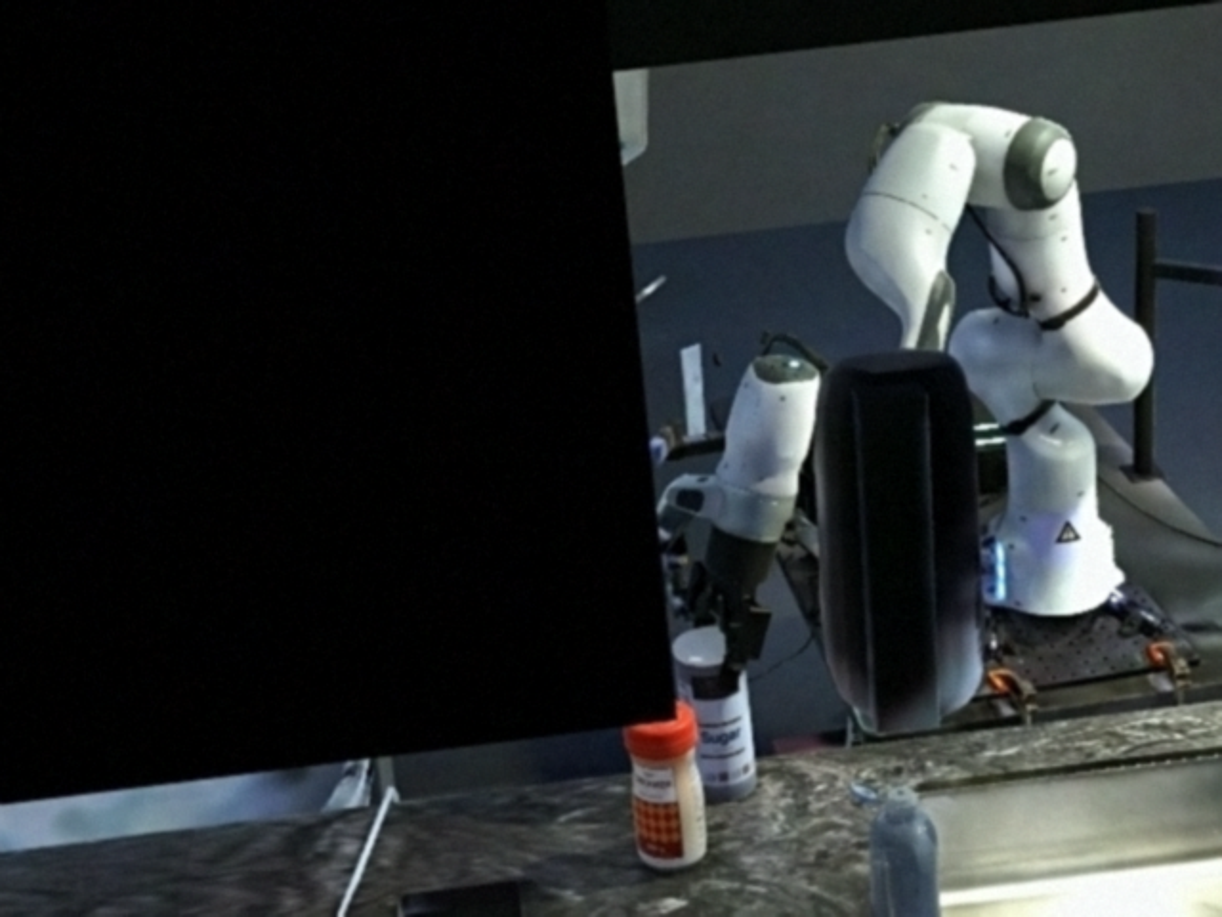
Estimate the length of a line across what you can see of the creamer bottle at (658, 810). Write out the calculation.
Real size ≈ 7.3 cm
Opposite edges: (634, 813), (704, 807)
Size in pixels = √((704 - 634)² + (813 - 807)²) = 70 px
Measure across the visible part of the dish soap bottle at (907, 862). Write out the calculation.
Real size ≈ 5.8 cm
Opposite edges: (870, 862), (938, 862)
Size in pixels = 938 - 870 = 68 px
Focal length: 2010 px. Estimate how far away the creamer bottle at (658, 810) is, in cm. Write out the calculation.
Distance from the camera = focal length × real size / size in pixels = 2010 × 7.3 / 70 = 209.6 cm
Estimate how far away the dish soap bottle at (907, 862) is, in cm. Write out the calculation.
Distance from the camera = focal length × real size / size in pixels = 2010 × 5.8 / 68 = 171.4 cm
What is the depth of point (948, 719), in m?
2.48
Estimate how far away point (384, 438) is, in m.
1.40
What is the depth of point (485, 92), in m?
1.30
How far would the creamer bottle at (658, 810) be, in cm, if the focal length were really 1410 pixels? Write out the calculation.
Distance from the camera = focal length × real size / size in pixels = 1410 × 7.3 / 70 = 147.0 cm
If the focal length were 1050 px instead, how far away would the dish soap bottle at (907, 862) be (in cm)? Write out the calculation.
Distance from the camera = focal length × real size / size in pixels = 1050 × 5.8 / 68 = 89.6 cm
